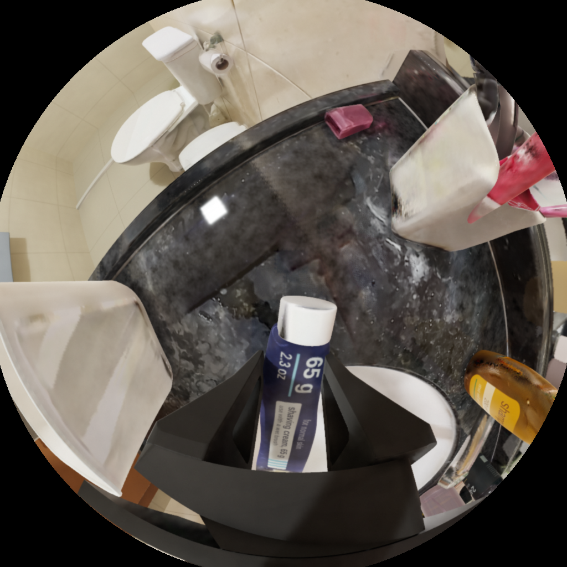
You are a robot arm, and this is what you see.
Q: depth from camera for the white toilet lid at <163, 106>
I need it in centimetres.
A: 55.9 cm
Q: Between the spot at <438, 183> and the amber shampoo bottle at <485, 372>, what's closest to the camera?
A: the spot at <438, 183>
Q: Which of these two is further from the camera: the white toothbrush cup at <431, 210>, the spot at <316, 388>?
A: the spot at <316, 388>
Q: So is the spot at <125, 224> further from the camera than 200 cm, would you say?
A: no
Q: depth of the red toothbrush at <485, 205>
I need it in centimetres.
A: 4.6 cm
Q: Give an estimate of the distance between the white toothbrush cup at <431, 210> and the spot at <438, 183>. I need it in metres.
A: 0.015 m
